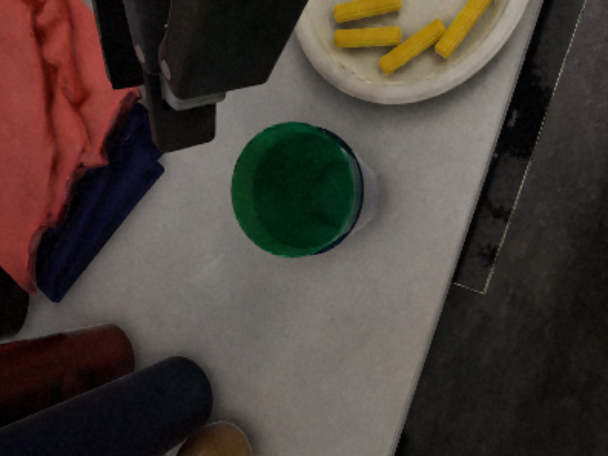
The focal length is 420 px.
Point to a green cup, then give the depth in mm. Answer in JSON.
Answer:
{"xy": [303, 163], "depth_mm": 303}

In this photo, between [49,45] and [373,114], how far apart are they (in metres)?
0.311

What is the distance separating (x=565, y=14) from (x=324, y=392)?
361 millimetres

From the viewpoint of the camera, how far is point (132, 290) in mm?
450

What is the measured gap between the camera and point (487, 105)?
0.921ft

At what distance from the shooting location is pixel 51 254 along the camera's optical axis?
1.584 ft

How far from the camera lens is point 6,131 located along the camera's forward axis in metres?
0.437

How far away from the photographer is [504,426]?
3.517 feet

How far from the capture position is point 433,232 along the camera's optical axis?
0.994ft

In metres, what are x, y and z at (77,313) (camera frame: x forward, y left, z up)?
(0.489, 0.228, -0.090)

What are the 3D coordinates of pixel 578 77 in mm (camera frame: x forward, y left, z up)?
(954, -696, 377)

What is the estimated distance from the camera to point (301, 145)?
279 mm

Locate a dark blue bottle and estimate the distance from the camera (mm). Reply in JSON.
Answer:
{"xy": [59, 444], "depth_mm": 295}

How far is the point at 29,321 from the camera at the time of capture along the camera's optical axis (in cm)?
52.6

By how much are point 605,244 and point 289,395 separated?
95.6cm
